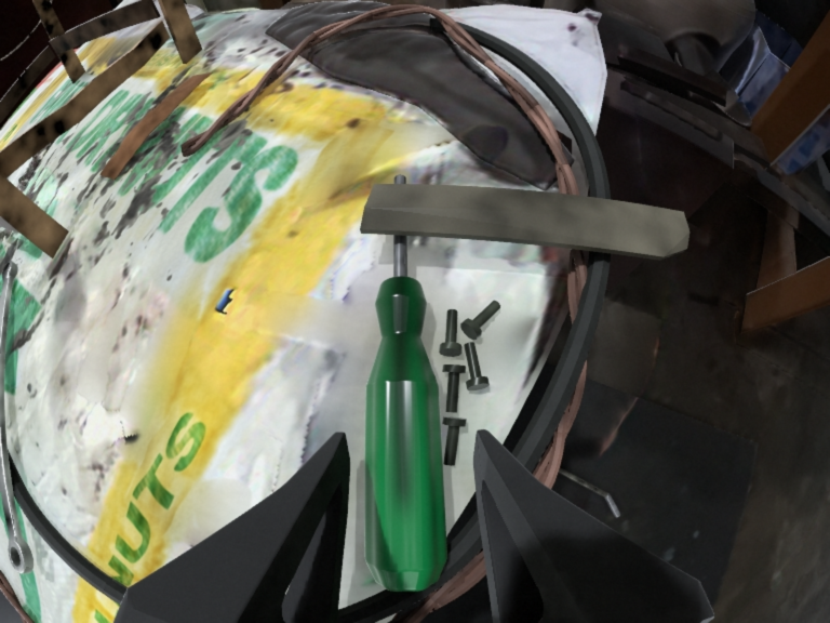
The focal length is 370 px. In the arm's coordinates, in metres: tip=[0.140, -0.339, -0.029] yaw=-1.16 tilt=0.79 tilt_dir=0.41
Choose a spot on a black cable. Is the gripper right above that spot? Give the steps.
Black cable: at (564, 368)
Where the gripper would land: (411, 446)
Error right in the image ≈ 0.054 m
Error up in the image ≈ 0.023 m
Image right, in the arm's axes = (cos(yaw), sin(yaw)) = (cos(-1.16), sin(-1.16)) = (0.399, -0.917)
Image up, in the arm's axes = (-sin(yaw), cos(yaw)) = (0.917, 0.399)
Move = error right × image right + error up × image up = 0.054 × (0.399, -0.917) + 0.023 × (0.917, 0.399) = (0.043, -0.040) m
New position = tip + move = (0.140, -0.339) + (0.043, -0.040) = (0.183, -0.379) m
Length of the move = √(0.043² + (-0.040)²) = 0.059 m
Lined up (within 0.02 m)? 0.059 ≥ 0.02, so no
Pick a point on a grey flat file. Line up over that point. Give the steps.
Grey flat file: at (616, 232)
Where the gripper would land: (411, 446)
Error right in the image ≈ 0.080 m
Error up in the image ≈ 0.071 m
Image right, in the arm's axes = (cos(yaw), sin(yaw)) = (cos(-1.16), sin(-1.16)) = (0.399, -0.917)
Image up, in the arm's axes = (-sin(yaw), cos(yaw)) = (0.917, 0.399)
Move = error right × image right + error up × image up = 0.080 × (0.399, -0.917) + 0.071 × (0.917, 0.399) = (0.097, -0.045) m
New position = tip + move = (0.140, -0.339) + (0.097, -0.045) = (0.237, -0.384) m
Length of the move = √(0.097² + (-0.045)²) = 0.107 m
Already lined up (within 0.02 m)? 0.107 ≥ 0.02, so no
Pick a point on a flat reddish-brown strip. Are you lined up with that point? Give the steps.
Flat reddish-brown strip: at (147, 120)
Where the gripper would land: (411, 446)
Error right in the image ≈ -0.162 m
Error up in the image ≈ 0.175 m
Image right, in the arm's axes = (cos(yaw), sin(yaw)) = (cos(-1.16), sin(-1.16)) = (0.399, -0.917)
Image up, in the arm's axes = (-sin(yaw), cos(yaw)) = (0.917, 0.399)
Move = error right × image right + error up × image up = -0.162 × (0.399, -0.917) + 0.175 × (0.917, 0.399) = (0.096, 0.218) m
New position = tip + move = (0.140, -0.339) + (0.096, 0.218) = (0.236, -0.121) m
Length of the move = √(0.096² + 0.218²) = 0.238 m
Lined up (within 0.02 m)? 0.238 ≥ 0.02, so no
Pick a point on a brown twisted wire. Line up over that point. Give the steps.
Brown twisted wire: at (563, 170)
Where the gripper would land: (411, 446)
Error right in the image ≈ 0.068 m
Error up in the image ≈ 0.107 m
Image right, in the arm's axes = (cos(yaw), sin(yaw)) = (cos(-1.16), sin(-1.16)) = (0.399, -0.917)
Image up, in the arm's axes = (-sin(yaw), cos(yaw)) = (0.917, 0.399)
Move = error right × image right + error up × image up = 0.068 × (0.399, -0.917) + 0.107 × (0.917, 0.399) = (0.125, -0.020) m
New position = tip + move = (0.140, -0.339) + (0.125, -0.020) = (0.265, -0.359) m
Length of the move = √(0.125² + (-0.020)²) = 0.127 m
Already lined up (within 0.02 m)? 0.127 ≥ 0.02, so no
